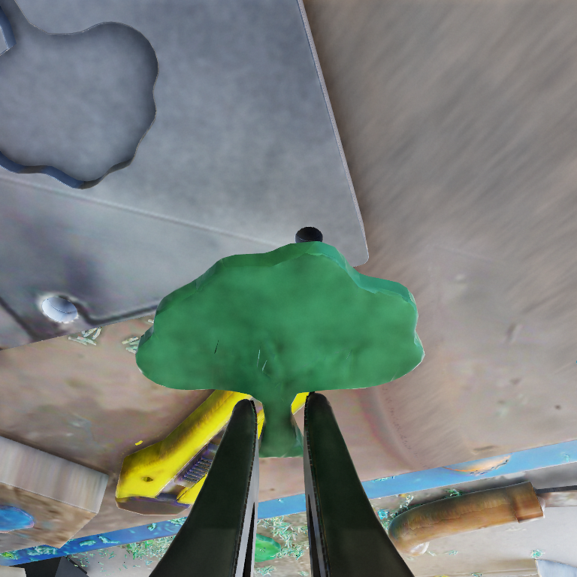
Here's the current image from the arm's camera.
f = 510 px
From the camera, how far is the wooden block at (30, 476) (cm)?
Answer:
24.3 cm
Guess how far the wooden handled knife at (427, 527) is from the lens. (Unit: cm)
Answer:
36.5 cm
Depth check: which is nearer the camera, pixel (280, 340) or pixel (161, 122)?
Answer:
Pixel (280, 340)
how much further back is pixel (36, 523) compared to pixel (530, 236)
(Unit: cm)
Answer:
9.5 cm
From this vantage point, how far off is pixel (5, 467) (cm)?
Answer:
23.9 cm
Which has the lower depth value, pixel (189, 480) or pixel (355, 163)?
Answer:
Pixel (355, 163)
